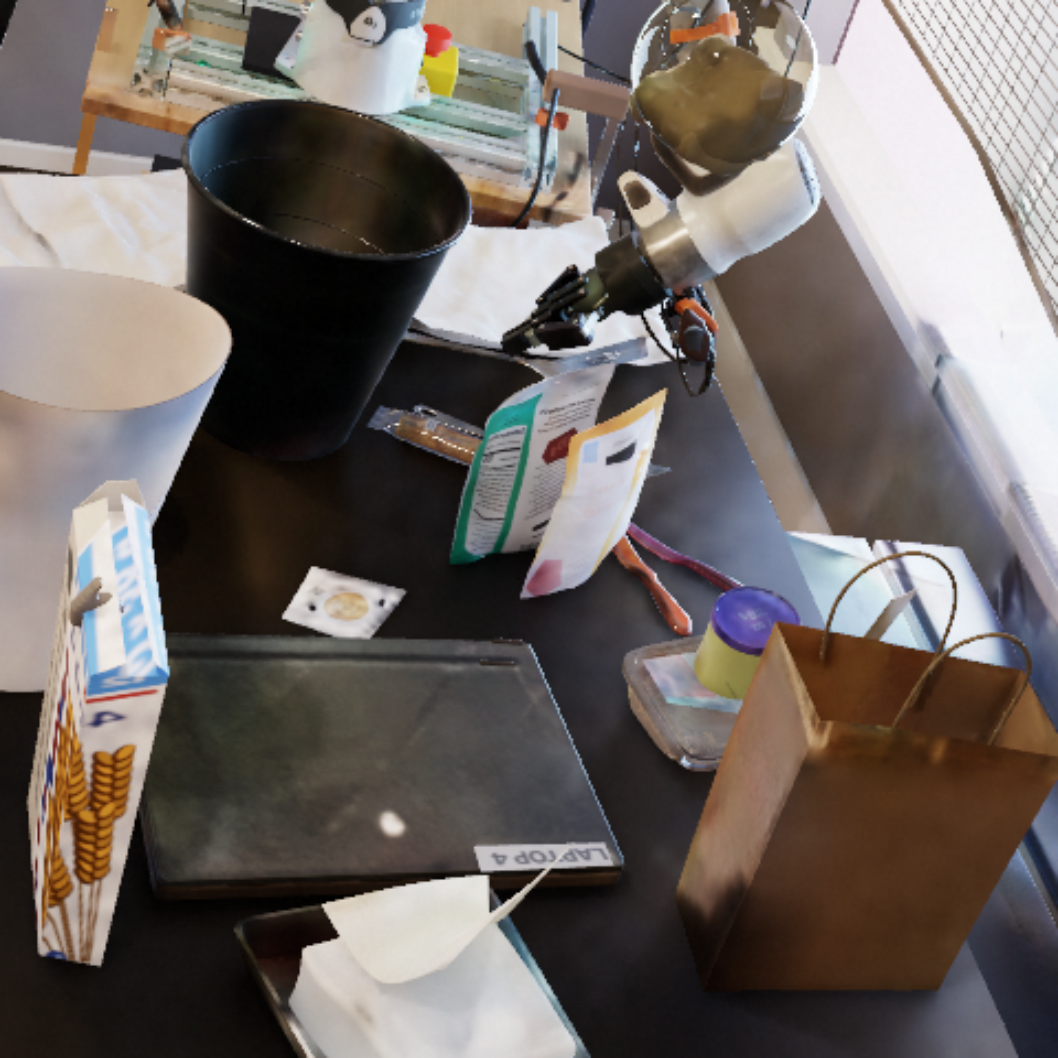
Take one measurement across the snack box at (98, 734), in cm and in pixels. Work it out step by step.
Physical size: about 35.9 cm
Edge pixels: (63, 958), (138, 485)
Size in pixels = sqrt((138 - 63)^2 + (958 - 485)^2) = 479 px
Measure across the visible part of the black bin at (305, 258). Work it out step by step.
Physical size: about 33.5 cm
Edge pixels: (323, 103), (335, 449)
Size in pixels = sqrt((335 - 323)^2 + (449 - 103)^2) = 346 px
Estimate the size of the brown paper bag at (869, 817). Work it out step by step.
Physical size: about 34.9 cm
Edge pixels: (801, 989), (958, 597)
Size in pixels = sqrt((958 - 801)^2 + (989 - 597)^2) = 422 px
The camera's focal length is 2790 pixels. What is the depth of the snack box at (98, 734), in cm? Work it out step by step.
Depth = focal length * physical size / size in pixels = 2790 * 35.9 / 479 = 209.1 cm
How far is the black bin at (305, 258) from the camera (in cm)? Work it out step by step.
Depth = focal length * physical size / size in pixels = 2790 * 33.5 / 346 = 270.1 cm
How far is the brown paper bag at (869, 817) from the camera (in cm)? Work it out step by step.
Depth = focal length * physical size / size in pixels = 2790 * 34.9 / 422 = 230.7 cm
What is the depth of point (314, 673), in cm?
240.7
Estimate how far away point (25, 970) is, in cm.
207.6
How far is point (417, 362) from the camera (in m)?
2.899
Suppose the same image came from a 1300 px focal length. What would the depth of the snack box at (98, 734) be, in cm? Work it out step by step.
Depth = focal length * physical size / size in pixels = 1300 * 35.9 / 479 = 97.4 cm
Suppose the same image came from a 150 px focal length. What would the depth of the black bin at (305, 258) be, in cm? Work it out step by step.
Depth = focal length * physical size / size in pixels = 150 * 33.5 / 346 = 14.5 cm
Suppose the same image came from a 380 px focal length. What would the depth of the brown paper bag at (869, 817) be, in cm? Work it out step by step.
Depth = focal length * physical size / size in pixels = 380 * 34.9 / 422 = 31.4 cm
